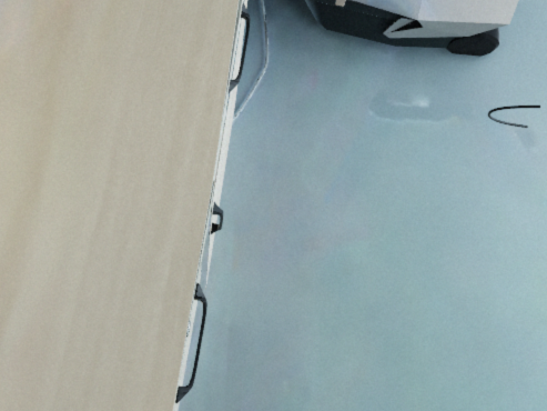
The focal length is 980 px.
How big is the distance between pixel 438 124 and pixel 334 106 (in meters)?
0.271

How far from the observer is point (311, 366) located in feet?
7.534

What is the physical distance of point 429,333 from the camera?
7.682 ft

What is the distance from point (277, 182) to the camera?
240.0 centimetres

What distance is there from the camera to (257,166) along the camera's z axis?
7.891 feet

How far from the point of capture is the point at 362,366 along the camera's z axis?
2307mm

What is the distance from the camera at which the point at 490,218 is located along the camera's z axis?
7.966 feet

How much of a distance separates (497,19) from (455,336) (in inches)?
30.29

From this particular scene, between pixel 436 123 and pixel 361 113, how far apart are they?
195mm

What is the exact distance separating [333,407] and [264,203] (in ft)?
1.685

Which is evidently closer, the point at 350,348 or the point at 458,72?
the point at 350,348

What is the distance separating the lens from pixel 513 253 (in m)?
2.410

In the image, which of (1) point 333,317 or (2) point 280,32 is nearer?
(1) point 333,317

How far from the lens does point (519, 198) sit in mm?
2448

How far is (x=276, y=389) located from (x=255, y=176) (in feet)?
1.700

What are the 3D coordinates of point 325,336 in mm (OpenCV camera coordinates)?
(124, 310, 2317)

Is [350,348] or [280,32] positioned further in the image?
[280,32]

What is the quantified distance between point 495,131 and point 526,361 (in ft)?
1.923

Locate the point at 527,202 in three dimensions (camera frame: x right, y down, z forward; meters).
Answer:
(0.641, -0.007, 2.447)

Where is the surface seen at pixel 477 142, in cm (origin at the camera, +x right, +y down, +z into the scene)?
(51.9, -16.0, 247.4)

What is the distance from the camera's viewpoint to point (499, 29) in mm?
2559
